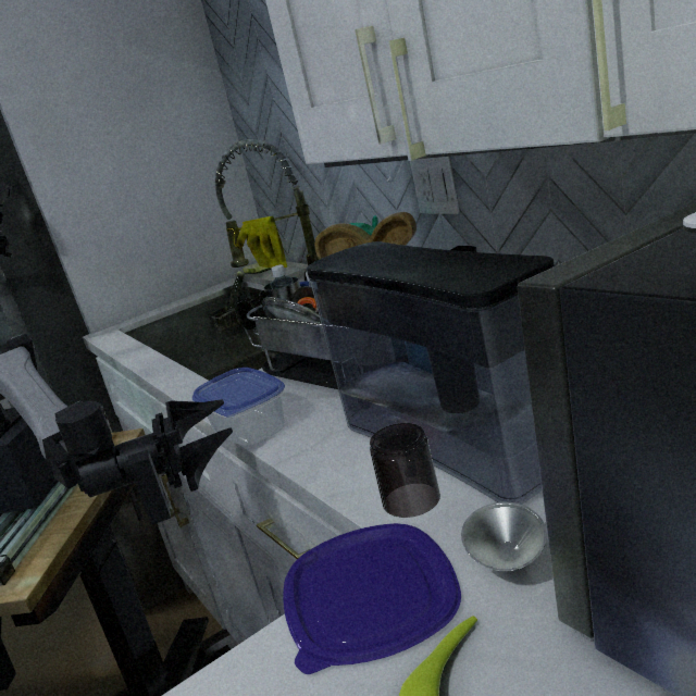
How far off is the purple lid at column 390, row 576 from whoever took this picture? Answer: 709 millimetres.
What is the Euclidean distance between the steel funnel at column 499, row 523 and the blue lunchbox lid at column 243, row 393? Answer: 507 millimetres.
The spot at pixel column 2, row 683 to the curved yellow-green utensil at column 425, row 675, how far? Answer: 963 millimetres.
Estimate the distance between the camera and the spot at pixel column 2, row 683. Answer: 1188 millimetres.
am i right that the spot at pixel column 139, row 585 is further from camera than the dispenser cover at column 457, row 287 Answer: Yes.
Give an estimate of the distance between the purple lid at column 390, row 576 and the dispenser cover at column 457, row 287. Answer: 309 millimetres.
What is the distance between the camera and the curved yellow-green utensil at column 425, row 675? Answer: 565 millimetres.
